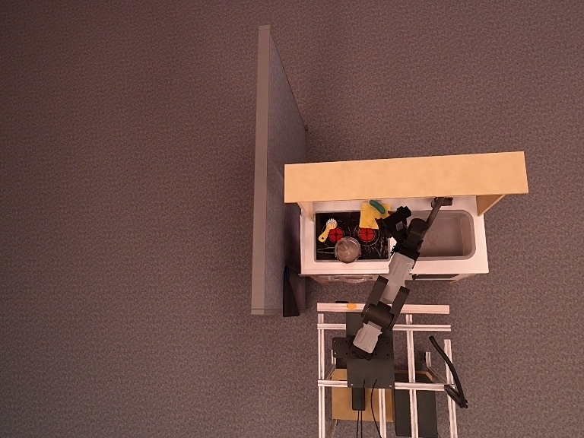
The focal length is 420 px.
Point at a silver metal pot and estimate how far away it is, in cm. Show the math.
Location: (347, 248)
Opposite edges: (336, 257), (345, 236)
Apparent span = √((345 − 336)² + (257 − 236)²) = 23 px
True span ≈ 8.4 cm
Distance from the camera = focal length × true span / apparent span = 420 × 8.4 / 23 = 153.4 cm
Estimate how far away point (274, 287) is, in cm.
148.8
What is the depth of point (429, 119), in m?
2.273
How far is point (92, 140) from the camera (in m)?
2.631
